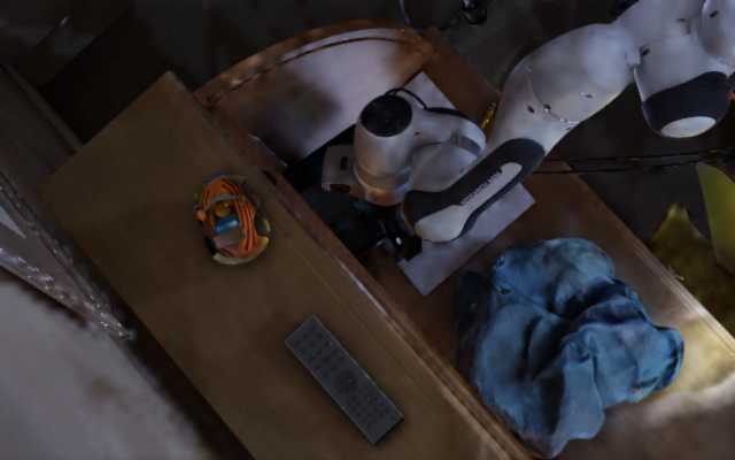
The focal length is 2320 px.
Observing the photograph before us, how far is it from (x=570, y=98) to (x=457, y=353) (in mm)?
528

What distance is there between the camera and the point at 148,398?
9.501ft

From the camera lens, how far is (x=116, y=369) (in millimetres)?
2858

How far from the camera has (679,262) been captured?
11.772 feet

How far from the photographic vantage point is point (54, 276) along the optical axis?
2825 mm

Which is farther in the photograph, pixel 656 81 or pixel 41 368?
pixel 656 81

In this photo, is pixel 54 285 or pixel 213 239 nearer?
pixel 54 285

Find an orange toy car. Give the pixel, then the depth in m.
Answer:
[232, 232], 2.977 m

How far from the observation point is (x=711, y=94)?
9.365 ft

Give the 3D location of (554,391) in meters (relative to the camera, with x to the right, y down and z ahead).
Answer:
(0.257, 0.222, 3.187)

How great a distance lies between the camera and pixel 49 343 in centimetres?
261.2

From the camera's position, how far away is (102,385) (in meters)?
2.688

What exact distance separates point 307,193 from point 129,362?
576mm

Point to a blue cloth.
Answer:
[598, 345]

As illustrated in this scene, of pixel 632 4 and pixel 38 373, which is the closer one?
pixel 38 373

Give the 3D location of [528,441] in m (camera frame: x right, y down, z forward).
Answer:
(0.224, 0.292, 3.214)

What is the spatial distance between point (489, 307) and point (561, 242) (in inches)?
5.53

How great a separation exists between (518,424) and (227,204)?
537 millimetres

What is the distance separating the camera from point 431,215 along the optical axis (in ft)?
10.141
